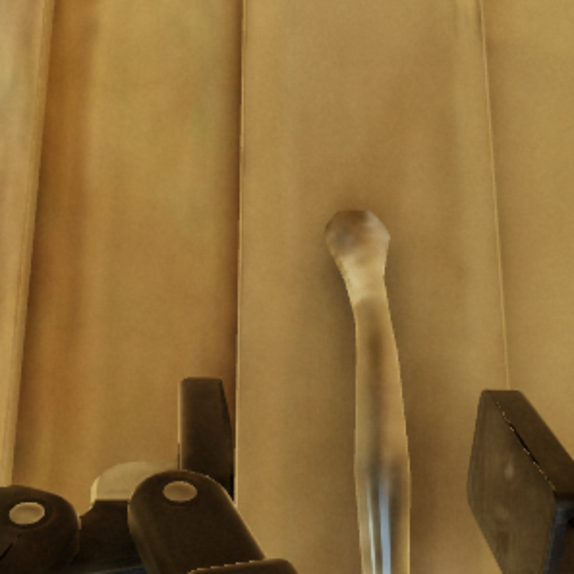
How distant is pixel x=466, y=343 from pixel x=176, y=128? Answer in cm.
9.0 centimetres

Find the depth of pixel x=51, y=51. Answer in cm.
25.3 centimetres

Relative to pixel x=414, y=368, how far back does pixel x=176, y=128 sit? Answer in cm.
3.7 centimetres

